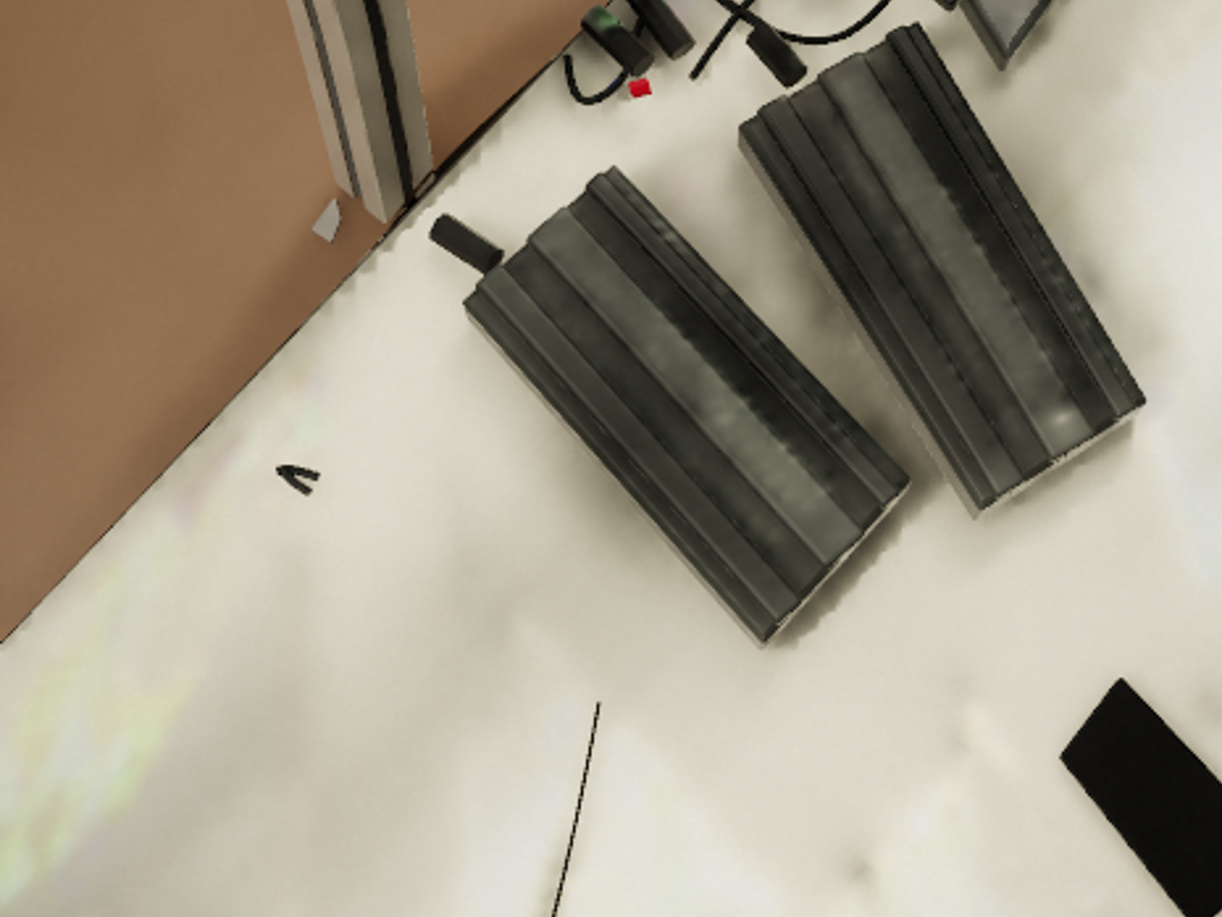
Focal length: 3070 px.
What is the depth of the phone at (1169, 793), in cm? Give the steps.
Physical size: about 6.1 cm
Edge pixels: (1122, 839), (1203, 763)
Size in the image = sqrt((1203 - 1122)^2 + (839 - 763)^2) = 111 px
Depth = focal length * physical size / size in the image = 3070 * 6.1 / 111 = 168.7 cm
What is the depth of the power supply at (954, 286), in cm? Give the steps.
Physical size: about 25.4 cm
Edge pixels: (820, 71), (1064, 462)
Size in the image = sqrt((1064 - 820)^2 + (462 - 71)^2) = 461 px
Depth = focal length * physical size / size in the image = 3070 * 25.4 / 461 = 169.1 cm
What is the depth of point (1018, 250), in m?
1.68
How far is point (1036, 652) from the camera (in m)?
1.69
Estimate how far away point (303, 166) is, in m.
1.71
